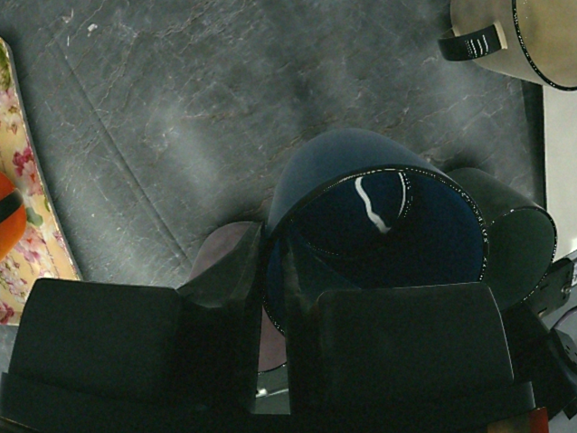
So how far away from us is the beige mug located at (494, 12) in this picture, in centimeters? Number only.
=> 15.0
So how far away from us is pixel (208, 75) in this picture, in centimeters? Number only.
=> 22.5
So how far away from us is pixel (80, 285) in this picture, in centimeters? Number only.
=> 3.5
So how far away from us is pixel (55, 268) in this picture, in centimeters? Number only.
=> 28.8
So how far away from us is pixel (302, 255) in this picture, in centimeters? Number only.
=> 10.3
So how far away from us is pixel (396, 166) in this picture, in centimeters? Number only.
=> 10.5
